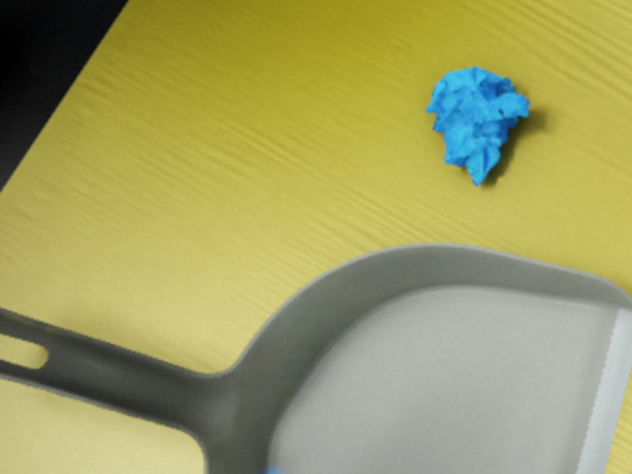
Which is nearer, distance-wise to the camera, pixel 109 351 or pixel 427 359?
pixel 109 351

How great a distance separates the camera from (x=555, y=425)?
73.4 cm

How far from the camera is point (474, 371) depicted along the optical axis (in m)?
0.745

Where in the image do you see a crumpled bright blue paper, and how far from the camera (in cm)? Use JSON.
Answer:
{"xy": [473, 137], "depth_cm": 75.0}

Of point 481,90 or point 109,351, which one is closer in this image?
point 109,351

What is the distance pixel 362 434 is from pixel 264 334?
2.98 inches

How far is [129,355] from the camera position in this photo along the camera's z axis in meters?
0.692

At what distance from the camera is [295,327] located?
28.27 inches

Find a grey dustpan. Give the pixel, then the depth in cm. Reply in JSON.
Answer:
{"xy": [355, 434], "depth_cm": 74.2}

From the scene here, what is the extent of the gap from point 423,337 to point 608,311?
0.278 ft

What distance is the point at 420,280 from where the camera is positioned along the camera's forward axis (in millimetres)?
745

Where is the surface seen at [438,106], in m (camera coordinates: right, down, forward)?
(0.056, -0.061, 0.762)

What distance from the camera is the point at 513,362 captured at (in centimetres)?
74.4

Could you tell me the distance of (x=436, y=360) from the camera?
74.8 centimetres

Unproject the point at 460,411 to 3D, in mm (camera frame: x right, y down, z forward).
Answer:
(65, 79, 740)

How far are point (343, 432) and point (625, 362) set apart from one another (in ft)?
0.432

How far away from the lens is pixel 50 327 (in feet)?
2.255

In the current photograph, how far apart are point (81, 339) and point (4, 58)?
2.144 ft
